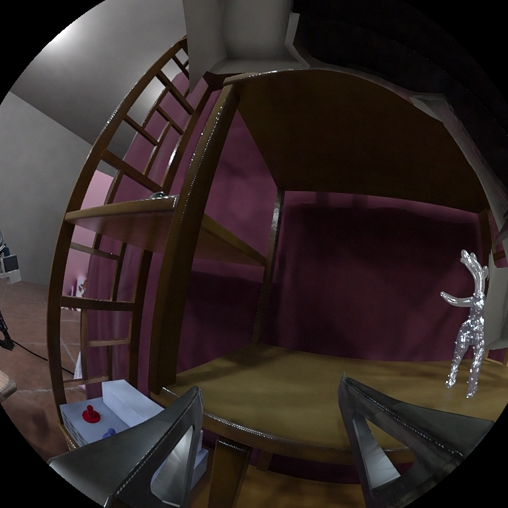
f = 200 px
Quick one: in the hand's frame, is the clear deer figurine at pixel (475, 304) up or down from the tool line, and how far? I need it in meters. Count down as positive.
-0.021
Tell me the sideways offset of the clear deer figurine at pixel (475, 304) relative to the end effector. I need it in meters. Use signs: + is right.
0.181
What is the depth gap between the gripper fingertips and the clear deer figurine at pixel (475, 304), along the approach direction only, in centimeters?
1.8
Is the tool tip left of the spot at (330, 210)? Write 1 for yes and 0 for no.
1
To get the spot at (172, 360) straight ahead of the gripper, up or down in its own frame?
down
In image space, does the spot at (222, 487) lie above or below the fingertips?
below
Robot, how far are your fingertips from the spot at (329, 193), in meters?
0.389
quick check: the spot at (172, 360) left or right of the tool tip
left
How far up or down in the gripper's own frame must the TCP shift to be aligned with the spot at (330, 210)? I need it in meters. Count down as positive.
-0.112
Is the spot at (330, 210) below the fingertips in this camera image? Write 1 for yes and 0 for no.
0
